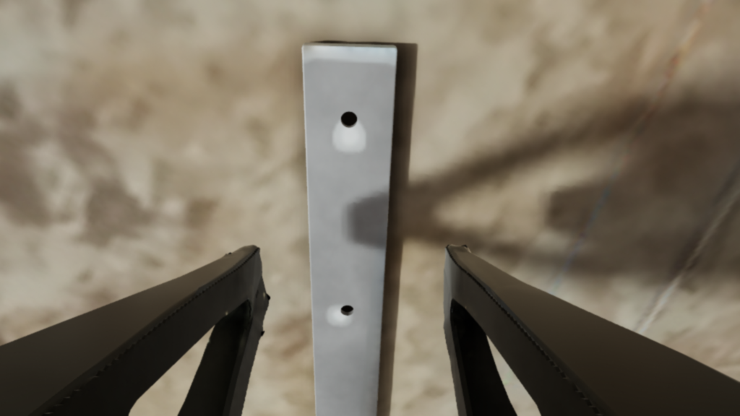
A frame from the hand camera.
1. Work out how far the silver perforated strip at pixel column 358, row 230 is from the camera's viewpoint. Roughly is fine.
13 cm.
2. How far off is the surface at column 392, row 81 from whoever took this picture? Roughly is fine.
11 cm.
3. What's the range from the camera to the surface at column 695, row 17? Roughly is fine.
11 cm.
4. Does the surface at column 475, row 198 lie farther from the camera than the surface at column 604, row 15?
Yes.
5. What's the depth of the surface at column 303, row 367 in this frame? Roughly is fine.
16 cm.
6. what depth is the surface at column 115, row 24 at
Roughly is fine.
11 cm.
